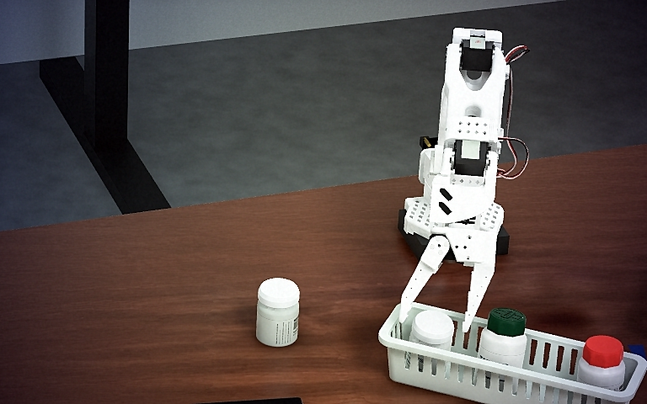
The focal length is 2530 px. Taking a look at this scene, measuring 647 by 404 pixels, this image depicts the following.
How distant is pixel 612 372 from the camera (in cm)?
241.9

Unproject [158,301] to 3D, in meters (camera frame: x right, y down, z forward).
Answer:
(-0.170, 0.103, 2.609)

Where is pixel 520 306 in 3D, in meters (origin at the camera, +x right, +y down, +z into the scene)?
(0.205, 0.109, 2.637)

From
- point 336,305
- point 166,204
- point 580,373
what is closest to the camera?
point 580,373

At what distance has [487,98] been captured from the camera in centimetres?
253.0

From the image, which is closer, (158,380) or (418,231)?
(158,380)

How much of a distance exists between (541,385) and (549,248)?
10.97 inches

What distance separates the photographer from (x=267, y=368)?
2.511 metres

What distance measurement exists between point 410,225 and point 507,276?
0.388 feet

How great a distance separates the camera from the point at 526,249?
2.741 metres

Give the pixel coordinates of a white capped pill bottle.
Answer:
(279, 292)

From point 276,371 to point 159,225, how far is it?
307mm

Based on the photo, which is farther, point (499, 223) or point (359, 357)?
point (499, 223)

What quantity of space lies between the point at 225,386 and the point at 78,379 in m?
0.144

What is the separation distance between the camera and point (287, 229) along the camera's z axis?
9.031 feet

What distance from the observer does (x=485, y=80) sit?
2.600 meters

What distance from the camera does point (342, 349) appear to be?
2.547m

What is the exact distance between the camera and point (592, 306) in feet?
8.677
